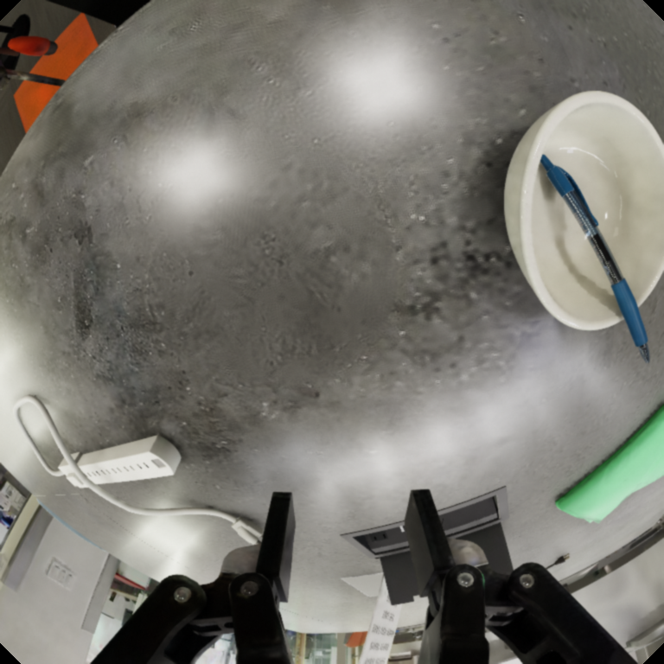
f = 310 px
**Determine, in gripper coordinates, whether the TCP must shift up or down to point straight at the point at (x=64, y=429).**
Down.

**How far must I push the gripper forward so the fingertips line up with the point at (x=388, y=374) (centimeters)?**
Roughly 12cm.

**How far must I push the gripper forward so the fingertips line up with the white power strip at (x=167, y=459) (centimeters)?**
Roughly 13cm.

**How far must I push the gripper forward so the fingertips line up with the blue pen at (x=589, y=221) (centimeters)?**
Roughly 5cm.

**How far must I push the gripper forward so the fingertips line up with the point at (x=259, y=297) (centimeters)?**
Roughly 11cm.

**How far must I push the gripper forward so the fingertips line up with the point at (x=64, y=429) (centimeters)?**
Roughly 16cm.

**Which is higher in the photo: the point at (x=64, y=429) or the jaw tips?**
The point at (x=64, y=429).

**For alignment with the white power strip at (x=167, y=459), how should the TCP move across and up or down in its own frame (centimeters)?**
Left by 17cm, then down by 10cm.

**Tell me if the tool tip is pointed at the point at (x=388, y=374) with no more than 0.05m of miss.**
yes

